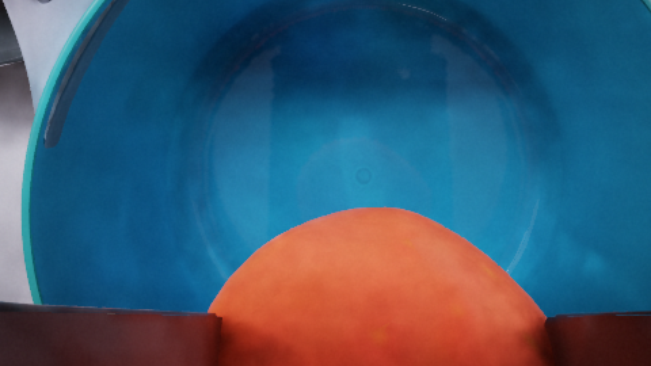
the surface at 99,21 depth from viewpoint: 4.5 inches.
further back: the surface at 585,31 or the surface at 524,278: The surface at 524,278.
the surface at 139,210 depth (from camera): 6.6 inches.
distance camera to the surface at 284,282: 3.4 inches.
